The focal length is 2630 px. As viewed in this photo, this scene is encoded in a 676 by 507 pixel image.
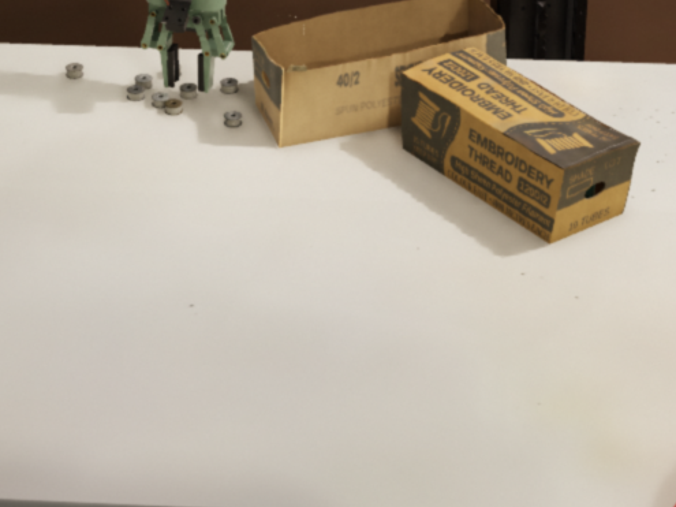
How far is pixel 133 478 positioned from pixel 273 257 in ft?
1.355

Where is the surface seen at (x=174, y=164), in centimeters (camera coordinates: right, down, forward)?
(-19.0, -10.3, 304.9)

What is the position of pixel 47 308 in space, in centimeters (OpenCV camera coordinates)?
(-31.1, 5.8, 280.2)

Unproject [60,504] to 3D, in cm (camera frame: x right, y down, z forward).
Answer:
(-16.9, 15.3, 159.7)

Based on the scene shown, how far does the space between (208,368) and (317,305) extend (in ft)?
0.527

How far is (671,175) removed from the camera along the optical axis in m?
3.031

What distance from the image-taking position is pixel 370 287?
2837 mm

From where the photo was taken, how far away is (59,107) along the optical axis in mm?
3160

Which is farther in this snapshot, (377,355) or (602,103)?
(602,103)

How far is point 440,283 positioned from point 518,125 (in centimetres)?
21.4

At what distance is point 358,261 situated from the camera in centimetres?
287.9

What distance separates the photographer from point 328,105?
10.067 ft

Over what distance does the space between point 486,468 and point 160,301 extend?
0.442 meters

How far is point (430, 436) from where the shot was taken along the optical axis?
8.582 feet

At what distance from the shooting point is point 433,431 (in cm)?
262.3

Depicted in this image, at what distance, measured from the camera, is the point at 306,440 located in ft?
8.561

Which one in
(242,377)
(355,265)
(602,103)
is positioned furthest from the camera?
(602,103)

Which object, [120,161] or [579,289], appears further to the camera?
[120,161]

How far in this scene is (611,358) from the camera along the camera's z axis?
272.8cm

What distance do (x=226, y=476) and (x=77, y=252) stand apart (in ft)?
1.430

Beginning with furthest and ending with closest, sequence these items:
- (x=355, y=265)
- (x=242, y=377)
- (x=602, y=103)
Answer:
(x=602, y=103) > (x=355, y=265) > (x=242, y=377)

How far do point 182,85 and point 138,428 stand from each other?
67.1 centimetres
